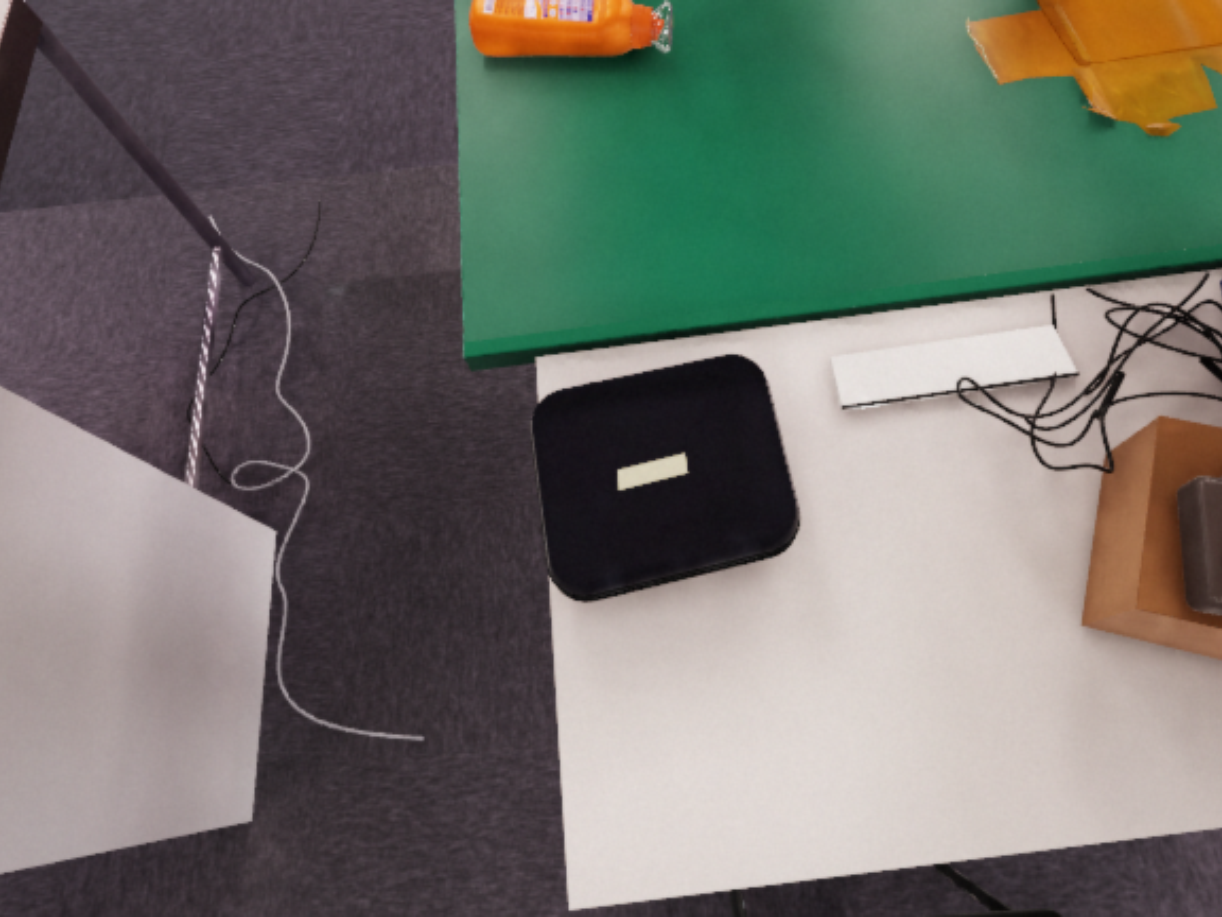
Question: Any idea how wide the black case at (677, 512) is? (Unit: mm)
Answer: 267 mm

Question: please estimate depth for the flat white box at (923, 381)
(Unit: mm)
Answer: 896 mm

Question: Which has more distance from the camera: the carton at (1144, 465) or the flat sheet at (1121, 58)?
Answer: the flat sheet

